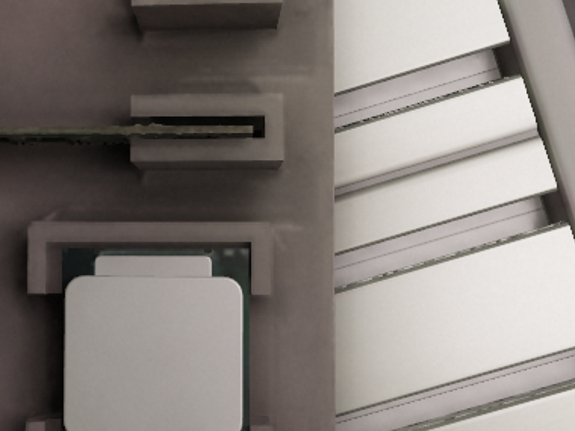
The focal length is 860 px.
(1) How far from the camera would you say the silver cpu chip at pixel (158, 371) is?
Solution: 20.0 cm
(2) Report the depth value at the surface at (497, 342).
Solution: 22.8 cm
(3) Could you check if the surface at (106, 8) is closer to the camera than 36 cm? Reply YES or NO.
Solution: YES
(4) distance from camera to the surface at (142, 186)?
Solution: 21.6 cm
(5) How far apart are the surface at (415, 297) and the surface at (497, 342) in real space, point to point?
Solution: 2.3 cm
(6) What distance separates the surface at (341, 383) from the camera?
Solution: 22.5 cm
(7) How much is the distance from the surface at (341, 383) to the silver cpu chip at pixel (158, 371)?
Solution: 5.1 cm
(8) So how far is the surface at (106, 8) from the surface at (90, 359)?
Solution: 8.9 cm
